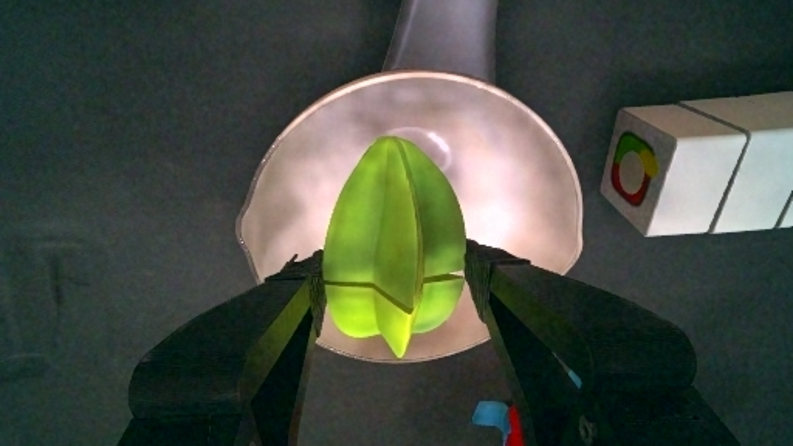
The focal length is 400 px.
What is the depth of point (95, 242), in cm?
18.0
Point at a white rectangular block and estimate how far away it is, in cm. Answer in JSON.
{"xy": [668, 169], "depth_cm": 12.7}
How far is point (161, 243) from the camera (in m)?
0.181
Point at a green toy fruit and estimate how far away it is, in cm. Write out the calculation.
Pixel: (415, 229)
Edge pixels: (382, 289), (425, 156)
Apparent size = sqrt((425 - 382)^2 + (289 - 156)^2) = 140 px
True size ≈ 4.4 cm
Depth = focal length * true size / apparent size = 400 * 4.4 / 140 = 12.6 cm
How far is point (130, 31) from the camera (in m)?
0.136
